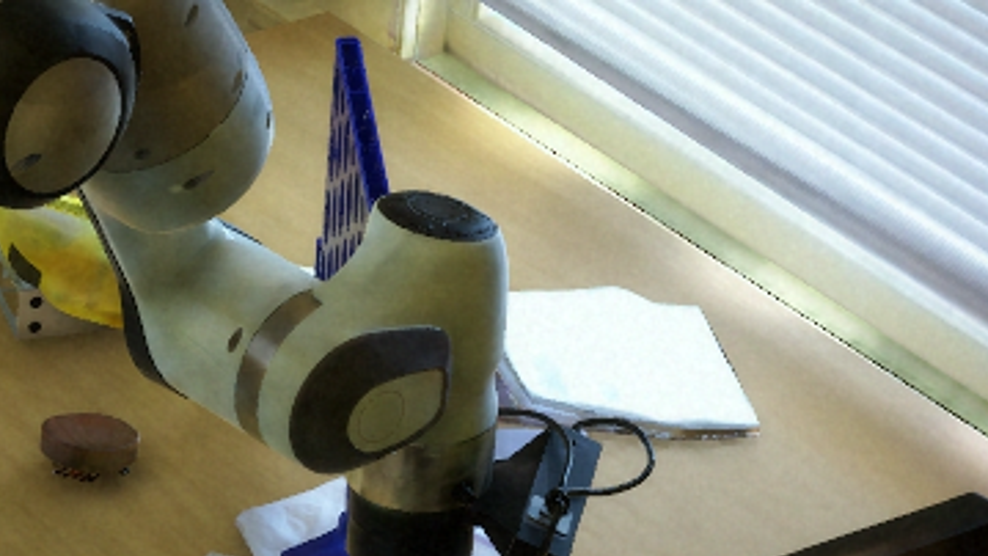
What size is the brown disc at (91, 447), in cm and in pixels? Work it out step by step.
Actual size ≈ 6.5 cm
Endpoints: (38, 447), (136, 447)
Apparent size = 136 - 38 = 98 px
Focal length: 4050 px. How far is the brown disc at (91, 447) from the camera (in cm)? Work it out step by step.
Depth = focal length × actual size / apparent size = 4050 × 6.5 / 98 = 268.6 cm
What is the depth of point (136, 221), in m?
2.08
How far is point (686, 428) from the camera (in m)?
2.78
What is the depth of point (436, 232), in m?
2.25
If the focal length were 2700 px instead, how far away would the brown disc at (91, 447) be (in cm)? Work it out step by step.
Depth = focal length × actual size / apparent size = 2700 × 6.5 / 98 = 179.1 cm
